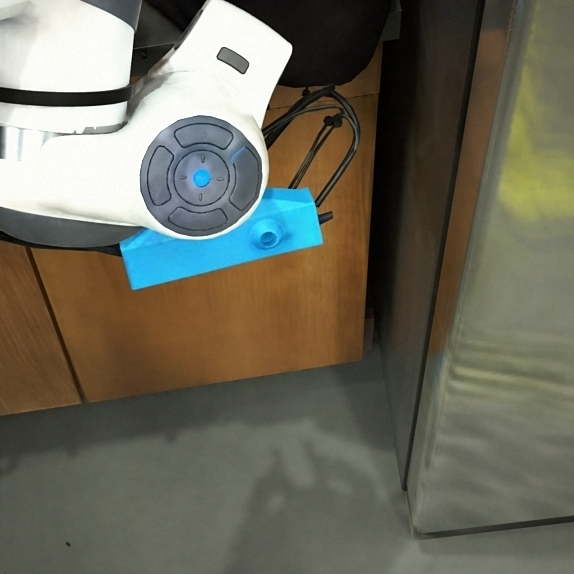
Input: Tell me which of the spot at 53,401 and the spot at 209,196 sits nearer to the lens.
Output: spot at 209,196
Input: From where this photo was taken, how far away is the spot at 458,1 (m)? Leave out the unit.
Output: 1.11
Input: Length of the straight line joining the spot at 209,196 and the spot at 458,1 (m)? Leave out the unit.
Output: 0.33
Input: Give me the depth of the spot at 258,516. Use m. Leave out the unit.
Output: 1.95
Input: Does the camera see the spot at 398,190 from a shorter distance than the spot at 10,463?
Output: yes
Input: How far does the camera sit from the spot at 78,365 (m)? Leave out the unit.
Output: 1.79
